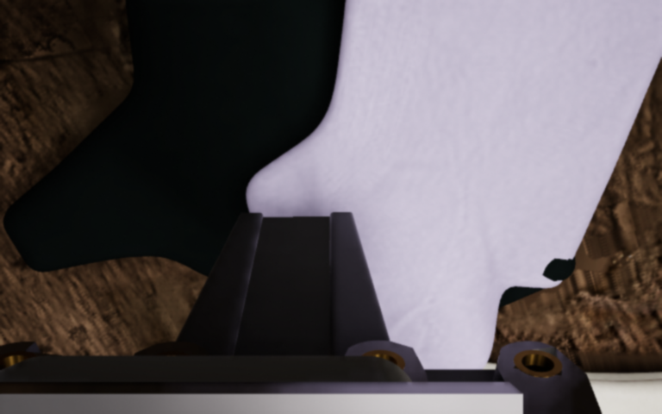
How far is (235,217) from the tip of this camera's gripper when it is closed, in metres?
0.03

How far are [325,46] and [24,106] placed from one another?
8.0 centimetres

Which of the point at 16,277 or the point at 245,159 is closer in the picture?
the point at 245,159

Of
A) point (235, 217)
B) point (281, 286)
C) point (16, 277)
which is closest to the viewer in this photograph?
point (281, 286)

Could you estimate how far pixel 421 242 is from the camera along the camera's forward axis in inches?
6.67

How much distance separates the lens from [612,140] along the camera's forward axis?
0.17m

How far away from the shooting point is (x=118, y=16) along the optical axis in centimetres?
18.6

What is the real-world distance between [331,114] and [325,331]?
0.217 ft

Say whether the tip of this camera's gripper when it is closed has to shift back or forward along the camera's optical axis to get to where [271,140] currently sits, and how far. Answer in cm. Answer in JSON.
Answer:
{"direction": "forward", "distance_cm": 1.9}

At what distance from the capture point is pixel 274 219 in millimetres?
153

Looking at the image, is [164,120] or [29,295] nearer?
[164,120]

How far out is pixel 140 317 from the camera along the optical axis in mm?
209

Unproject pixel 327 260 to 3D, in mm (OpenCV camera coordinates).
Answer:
(-1, 10, 136)

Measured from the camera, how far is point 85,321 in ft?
0.69

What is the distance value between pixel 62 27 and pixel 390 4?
0.271 feet

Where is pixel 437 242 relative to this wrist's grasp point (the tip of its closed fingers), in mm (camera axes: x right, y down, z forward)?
(31, -5, 13)

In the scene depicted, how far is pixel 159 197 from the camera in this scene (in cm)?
18.2

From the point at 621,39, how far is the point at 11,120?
146 millimetres

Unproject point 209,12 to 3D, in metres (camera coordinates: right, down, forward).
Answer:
(-0.027, -0.043, 0.167)

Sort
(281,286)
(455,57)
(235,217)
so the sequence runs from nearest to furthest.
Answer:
(281,286) < (455,57) < (235,217)

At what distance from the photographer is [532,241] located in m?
0.18

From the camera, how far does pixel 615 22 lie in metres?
0.16

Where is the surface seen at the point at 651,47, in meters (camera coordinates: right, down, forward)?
(0.067, -0.034, 0.160)

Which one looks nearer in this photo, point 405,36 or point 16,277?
point 405,36

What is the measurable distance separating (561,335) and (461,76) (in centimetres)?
8.9

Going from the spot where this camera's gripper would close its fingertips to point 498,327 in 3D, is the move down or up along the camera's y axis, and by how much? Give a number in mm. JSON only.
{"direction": "down", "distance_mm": 21}

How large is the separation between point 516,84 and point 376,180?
0.04 m
